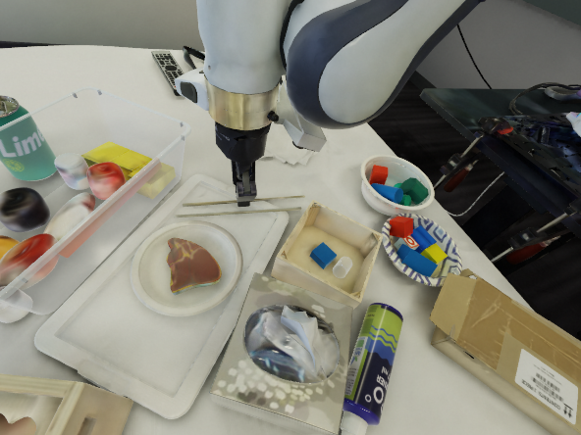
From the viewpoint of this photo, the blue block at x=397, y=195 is 50.2 centimetres away.
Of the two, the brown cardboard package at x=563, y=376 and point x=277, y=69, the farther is the brown cardboard package at x=563, y=376.
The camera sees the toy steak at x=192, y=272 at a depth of 38.8 centimetres.
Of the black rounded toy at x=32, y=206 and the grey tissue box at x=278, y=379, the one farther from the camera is the black rounded toy.
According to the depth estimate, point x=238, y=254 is 41.9 centimetres from the camera.
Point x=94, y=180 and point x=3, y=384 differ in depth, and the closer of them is point x=3, y=384.
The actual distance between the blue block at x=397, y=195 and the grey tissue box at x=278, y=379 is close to 38.5 centimetres.
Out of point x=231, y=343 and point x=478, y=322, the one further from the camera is point x=478, y=322.
